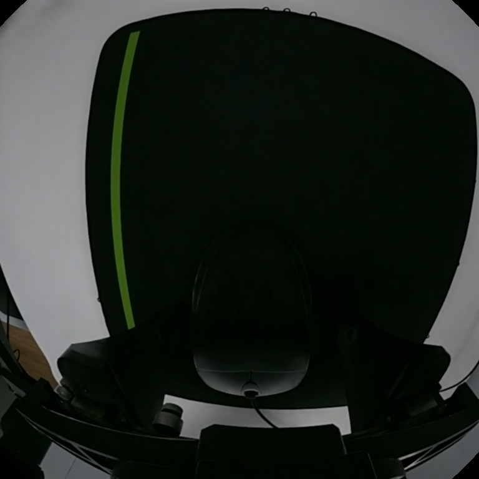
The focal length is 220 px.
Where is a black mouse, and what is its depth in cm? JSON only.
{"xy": [229, 323], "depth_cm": 7.7}
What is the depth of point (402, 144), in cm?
8.5
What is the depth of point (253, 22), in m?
0.073
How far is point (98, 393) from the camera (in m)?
0.047
